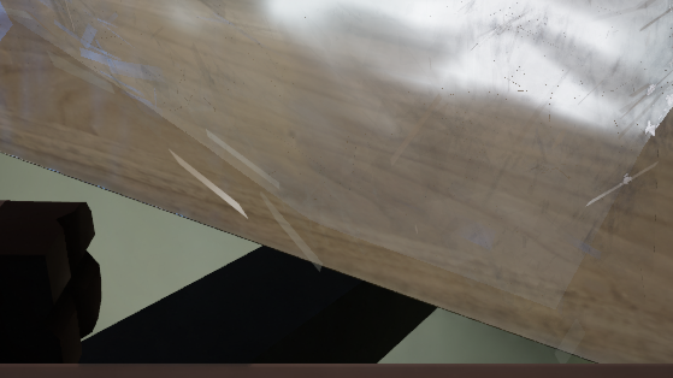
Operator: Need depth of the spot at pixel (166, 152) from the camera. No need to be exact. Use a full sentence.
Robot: The scene depth at the spot at pixel (166, 152) is 45 centimetres.
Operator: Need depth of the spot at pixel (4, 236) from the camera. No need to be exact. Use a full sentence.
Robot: The scene depth at the spot at pixel (4, 236) is 9 centimetres.
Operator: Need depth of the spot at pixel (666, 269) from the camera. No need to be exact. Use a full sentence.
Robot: The scene depth at the spot at pixel (666, 269) is 33 centimetres.
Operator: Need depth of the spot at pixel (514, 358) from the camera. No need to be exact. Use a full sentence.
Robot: The scene depth at the spot at pixel (514, 358) is 135 centimetres.
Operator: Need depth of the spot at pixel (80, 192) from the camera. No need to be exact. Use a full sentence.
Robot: The scene depth at the spot at pixel (80, 192) is 179 centimetres.
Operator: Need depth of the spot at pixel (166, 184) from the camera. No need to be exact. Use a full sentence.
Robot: The scene depth at the spot at pixel (166, 184) is 46 centimetres.
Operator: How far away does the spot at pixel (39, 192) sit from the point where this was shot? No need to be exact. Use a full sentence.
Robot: From where the picture was taken, the spot at pixel (39, 192) is about 186 centimetres away.
